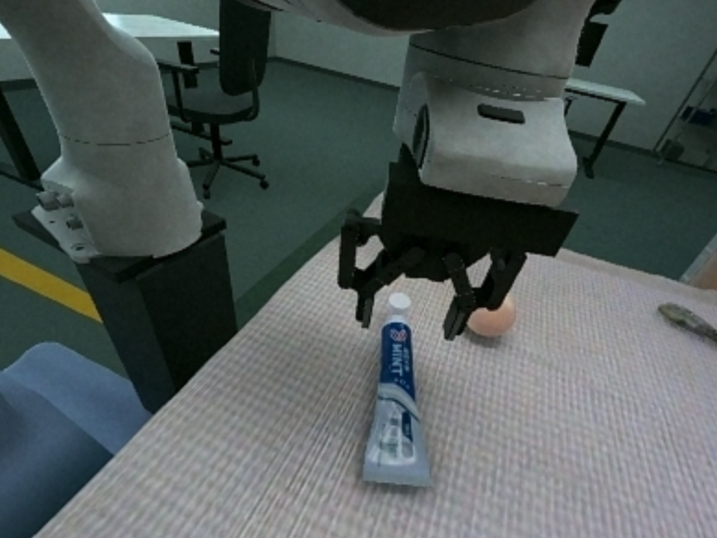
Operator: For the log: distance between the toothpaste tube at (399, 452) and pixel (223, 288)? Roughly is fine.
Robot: ~42 centimeters
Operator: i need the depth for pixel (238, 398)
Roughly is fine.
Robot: ~34 centimeters
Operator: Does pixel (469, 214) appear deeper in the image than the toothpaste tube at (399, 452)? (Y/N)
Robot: N
